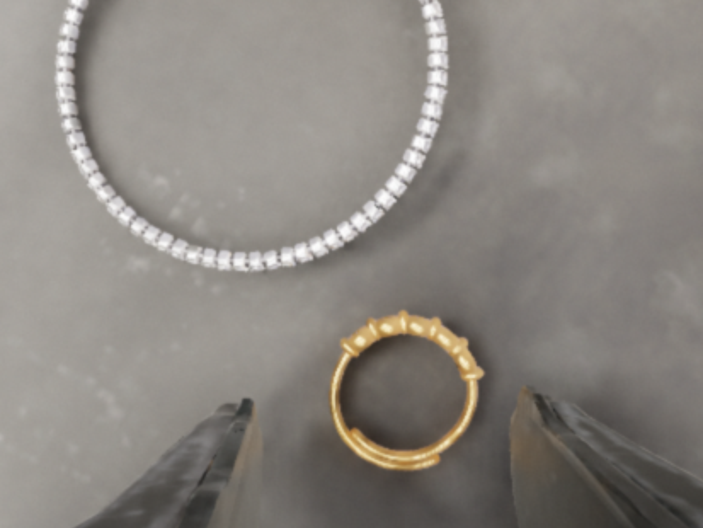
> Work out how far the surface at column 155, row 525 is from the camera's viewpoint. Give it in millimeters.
61 mm
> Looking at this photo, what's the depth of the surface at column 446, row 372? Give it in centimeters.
12.1 cm
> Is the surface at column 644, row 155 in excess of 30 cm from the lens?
No
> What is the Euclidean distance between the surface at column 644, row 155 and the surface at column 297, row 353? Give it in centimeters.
5.8 cm
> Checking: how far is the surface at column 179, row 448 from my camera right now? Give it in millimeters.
82 mm
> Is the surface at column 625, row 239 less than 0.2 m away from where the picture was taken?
Yes
